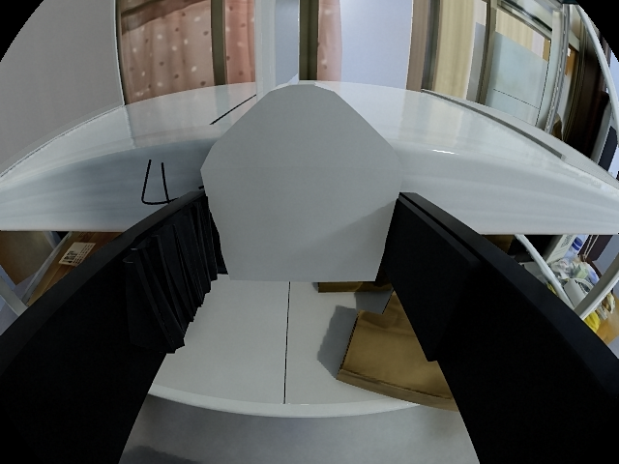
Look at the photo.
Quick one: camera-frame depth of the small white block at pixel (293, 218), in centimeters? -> 7.7 centimeters
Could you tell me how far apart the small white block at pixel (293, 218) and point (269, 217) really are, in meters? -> 0.008 meters
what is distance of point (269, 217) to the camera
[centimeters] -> 7.7 centimeters
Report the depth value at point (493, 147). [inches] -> 4.0 inches
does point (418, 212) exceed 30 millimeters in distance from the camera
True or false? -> true
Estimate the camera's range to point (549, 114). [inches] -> 14.6 inches
